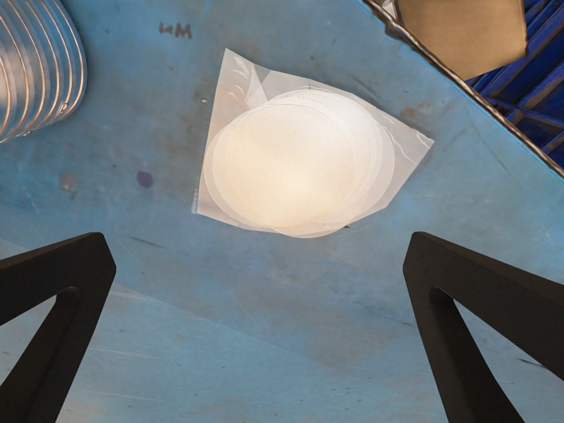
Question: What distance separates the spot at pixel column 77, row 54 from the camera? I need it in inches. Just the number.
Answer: 5

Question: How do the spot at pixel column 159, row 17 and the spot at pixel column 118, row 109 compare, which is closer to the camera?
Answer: spot at pixel column 159, row 17

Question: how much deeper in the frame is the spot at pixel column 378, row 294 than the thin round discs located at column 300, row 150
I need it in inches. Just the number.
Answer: 3

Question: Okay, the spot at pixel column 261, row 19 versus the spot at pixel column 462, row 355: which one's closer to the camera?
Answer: spot at pixel column 462, row 355

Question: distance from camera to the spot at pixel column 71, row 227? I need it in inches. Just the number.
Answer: 7

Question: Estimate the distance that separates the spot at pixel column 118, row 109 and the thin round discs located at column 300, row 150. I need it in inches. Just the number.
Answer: 4

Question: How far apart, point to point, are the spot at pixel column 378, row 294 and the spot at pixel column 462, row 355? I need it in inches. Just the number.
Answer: 6

